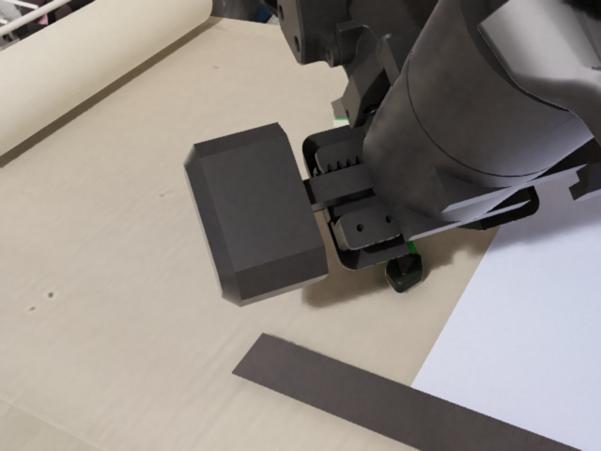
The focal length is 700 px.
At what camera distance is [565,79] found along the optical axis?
0.150 meters

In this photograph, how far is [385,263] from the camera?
1.164ft

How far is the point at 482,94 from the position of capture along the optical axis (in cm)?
16.8

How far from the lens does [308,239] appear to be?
0.816 feet

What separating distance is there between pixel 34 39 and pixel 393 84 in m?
0.350

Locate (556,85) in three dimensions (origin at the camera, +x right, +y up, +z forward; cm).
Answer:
(5.6, 3.0, 15.2)

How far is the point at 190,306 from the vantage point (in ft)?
1.134

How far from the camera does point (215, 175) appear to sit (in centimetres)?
25.0

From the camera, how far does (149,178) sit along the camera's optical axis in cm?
43.9

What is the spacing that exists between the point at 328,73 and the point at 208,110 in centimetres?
9.6

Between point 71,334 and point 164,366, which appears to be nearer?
point 164,366

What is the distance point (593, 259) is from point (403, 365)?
11.3 cm

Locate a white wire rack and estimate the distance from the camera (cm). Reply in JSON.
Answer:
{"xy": [18, 23], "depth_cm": 51.8}

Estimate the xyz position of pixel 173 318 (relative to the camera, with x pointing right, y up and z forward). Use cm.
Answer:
(-6.2, -4.6, 34.0)

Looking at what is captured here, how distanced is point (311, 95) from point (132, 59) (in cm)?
14.8

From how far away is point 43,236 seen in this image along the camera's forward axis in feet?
1.327

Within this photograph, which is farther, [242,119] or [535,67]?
[242,119]

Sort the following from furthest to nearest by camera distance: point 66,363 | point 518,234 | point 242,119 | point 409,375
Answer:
1. point 242,119
2. point 518,234
3. point 66,363
4. point 409,375
